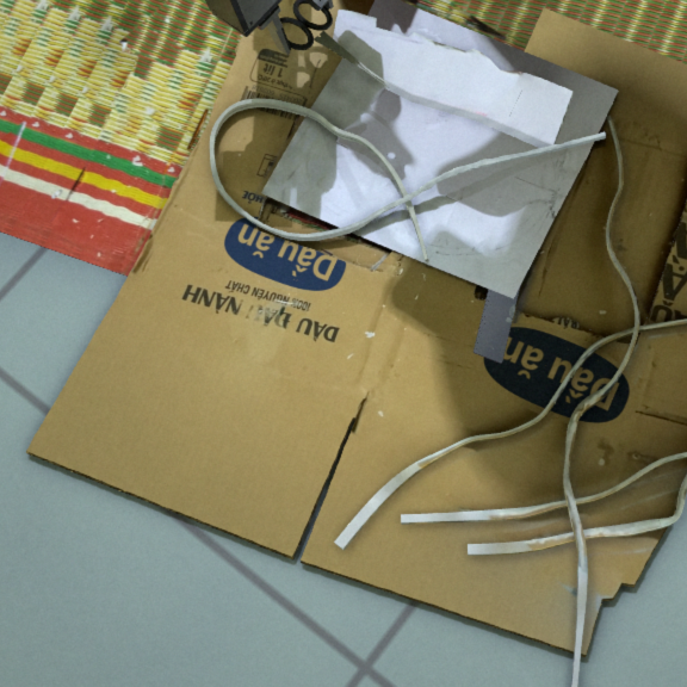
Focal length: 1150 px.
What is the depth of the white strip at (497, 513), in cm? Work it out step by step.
Physical size ≈ 14.1 cm
Edges: (400, 522), (559, 508)
Size in pixels = √((559 − 400)² + (522 − 508)²) = 160 px
Depth = focal length × physical size ÷ size in pixels = 1150 × 14.1 ÷ 160 = 101.3 cm
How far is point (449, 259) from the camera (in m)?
1.09
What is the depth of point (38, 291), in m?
1.11
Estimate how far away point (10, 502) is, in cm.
105.0
